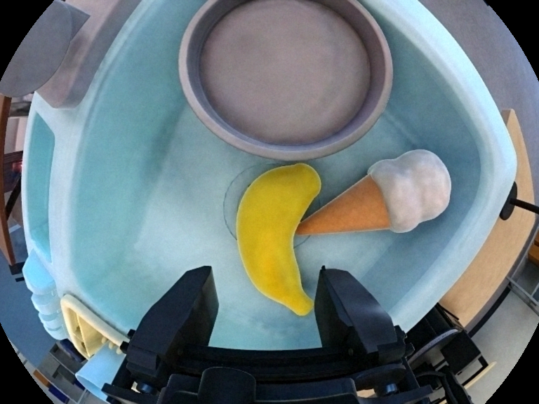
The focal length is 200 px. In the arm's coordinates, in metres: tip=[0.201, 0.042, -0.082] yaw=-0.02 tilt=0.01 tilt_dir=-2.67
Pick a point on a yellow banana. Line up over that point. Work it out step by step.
Yellow banana: pixel (271, 236)
Going straight down, the gripper lands at: (266, 273)
Gap right in the picture ≈ 0.003 m
Gap up in the picture ≈ 0.022 m
Picture right, in the arm's axes = (cos(yaw), sin(yaw)) = (cos(-0.02), sin(-0.02)) = (1.000, -0.020)
Picture up, in the arm's axes = (-sin(yaw), cos(yaw)) = (0.020, 1.000)
Move = gap right · picture right + gap up · picture up = 0.003 · (1.000, -0.020) + 0.022 · (0.020, 1.000) = (0.003, 0.022) m
Target = tip + move = (0.201, 0.042) + (0.003, 0.022) = (0.204, 0.064) m
Length of the move = √(0.003² + 0.022²) = 0.022 m
Lined up before moving (within 0.02 m)? 0.022 ≥ 0.02, so no
